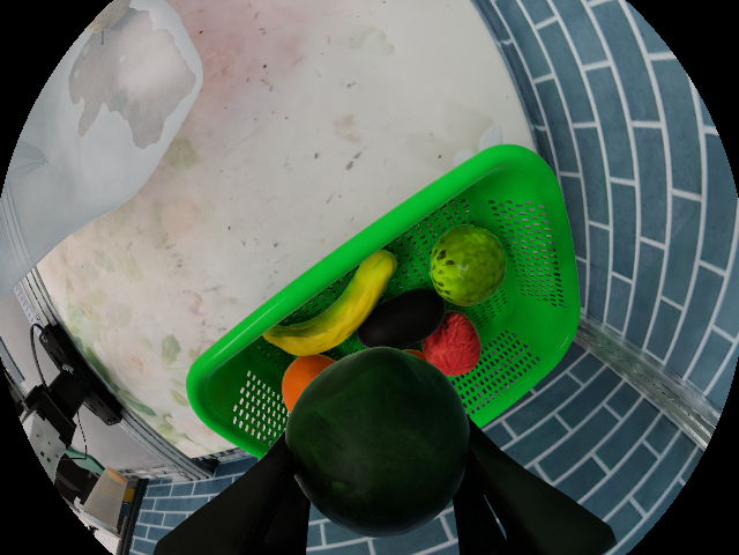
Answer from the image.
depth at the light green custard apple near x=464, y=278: 21 centimeters
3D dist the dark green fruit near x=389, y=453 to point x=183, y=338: 29 centimeters
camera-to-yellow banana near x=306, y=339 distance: 24 centimeters
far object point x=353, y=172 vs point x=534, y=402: point x=534, y=402
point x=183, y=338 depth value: 24 centimeters
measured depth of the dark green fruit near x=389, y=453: 5 centimeters
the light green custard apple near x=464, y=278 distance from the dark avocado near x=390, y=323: 8 centimeters
